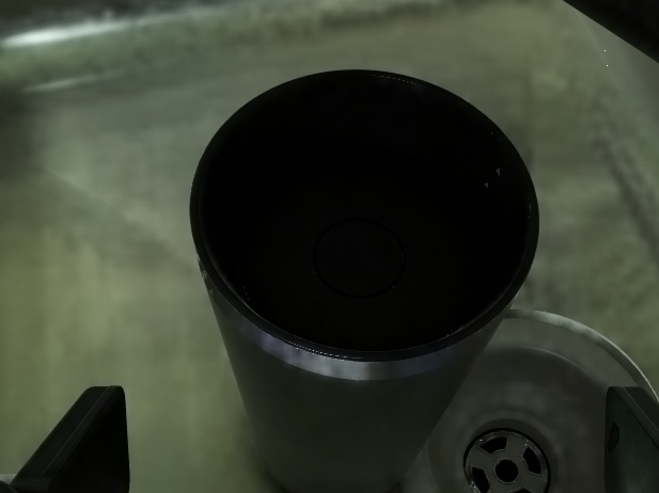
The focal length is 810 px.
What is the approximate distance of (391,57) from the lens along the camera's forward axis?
0.433 m

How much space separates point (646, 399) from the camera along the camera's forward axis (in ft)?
0.433

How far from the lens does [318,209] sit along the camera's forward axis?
0.232 metres

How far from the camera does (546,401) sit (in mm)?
374

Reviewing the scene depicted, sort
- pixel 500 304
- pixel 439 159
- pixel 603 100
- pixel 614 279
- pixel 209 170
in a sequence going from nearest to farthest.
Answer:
pixel 500 304, pixel 209 170, pixel 439 159, pixel 614 279, pixel 603 100

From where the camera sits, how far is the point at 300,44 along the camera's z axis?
43.6cm

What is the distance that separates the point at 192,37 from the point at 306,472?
25.1cm

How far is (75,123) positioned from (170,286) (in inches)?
4.15

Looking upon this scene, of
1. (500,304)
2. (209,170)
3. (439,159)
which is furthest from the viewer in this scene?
(439,159)

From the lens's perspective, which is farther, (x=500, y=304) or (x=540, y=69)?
(x=540, y=69)

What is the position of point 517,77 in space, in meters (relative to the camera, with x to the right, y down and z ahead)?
(0.099, -0.089, 0.428)

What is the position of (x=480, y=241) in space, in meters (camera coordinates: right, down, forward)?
(0.042, -0.001, 0.226)

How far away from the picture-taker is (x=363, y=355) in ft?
0.583

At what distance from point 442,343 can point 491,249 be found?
48 millimetres

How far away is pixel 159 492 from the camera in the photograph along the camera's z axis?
0.322 meters

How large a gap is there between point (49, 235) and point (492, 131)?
241mm

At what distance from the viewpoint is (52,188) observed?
0.394 metres

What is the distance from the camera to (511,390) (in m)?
0.377

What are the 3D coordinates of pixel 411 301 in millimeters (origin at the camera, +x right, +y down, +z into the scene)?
(22, 15, 217)

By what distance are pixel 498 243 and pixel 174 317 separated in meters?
0.188

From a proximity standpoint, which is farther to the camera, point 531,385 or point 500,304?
point 531,385

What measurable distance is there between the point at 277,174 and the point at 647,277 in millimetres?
207
